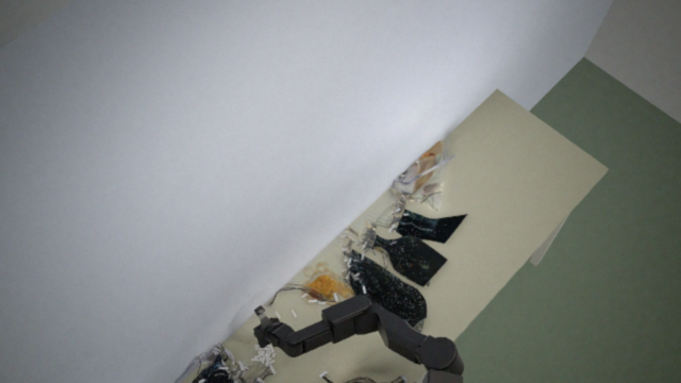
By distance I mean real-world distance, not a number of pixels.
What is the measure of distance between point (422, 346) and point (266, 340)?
0.567 meters

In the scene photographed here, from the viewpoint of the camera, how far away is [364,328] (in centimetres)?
373.1

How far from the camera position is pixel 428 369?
3.485m

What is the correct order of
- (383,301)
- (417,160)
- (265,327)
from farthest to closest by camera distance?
(417,160)
(383,301)
(265,327)

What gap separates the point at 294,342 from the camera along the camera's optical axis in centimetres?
363.0

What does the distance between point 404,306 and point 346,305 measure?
0.367 meters

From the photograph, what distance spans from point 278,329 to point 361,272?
1.661 ft

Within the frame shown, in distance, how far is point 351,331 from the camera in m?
3.713

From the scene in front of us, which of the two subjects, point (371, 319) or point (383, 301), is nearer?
point (371, 319)

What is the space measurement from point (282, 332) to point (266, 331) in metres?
0.083

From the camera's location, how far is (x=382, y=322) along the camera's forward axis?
3659mm

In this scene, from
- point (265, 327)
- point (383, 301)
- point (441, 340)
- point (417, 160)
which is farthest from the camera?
point (417, 160)

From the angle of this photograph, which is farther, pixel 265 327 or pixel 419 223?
pixel 419 223

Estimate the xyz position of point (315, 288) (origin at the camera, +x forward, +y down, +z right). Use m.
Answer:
(4.016, 0.357, -0.092)

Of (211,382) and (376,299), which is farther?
(376,299)

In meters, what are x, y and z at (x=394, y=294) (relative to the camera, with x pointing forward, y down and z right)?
(4.047, 0.379, 0.198)

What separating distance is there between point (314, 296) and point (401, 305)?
32.2 centimetres

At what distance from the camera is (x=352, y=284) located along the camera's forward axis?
4.066m

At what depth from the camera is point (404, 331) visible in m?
3.614

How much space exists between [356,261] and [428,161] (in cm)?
58.9

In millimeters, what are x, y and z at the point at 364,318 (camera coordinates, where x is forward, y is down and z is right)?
(3708, 430, 81)

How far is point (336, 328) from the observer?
3671 millimetres

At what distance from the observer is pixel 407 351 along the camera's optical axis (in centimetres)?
357.5
